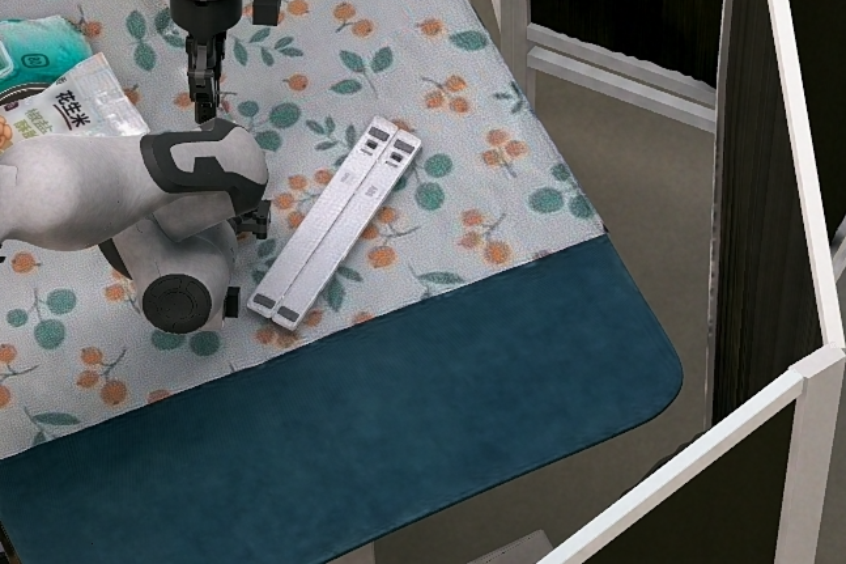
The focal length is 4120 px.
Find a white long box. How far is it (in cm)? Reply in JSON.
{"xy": [323, 247], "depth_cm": 439.9}
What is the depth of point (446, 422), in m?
4.324
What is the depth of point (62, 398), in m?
4.320
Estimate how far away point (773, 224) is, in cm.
371.3
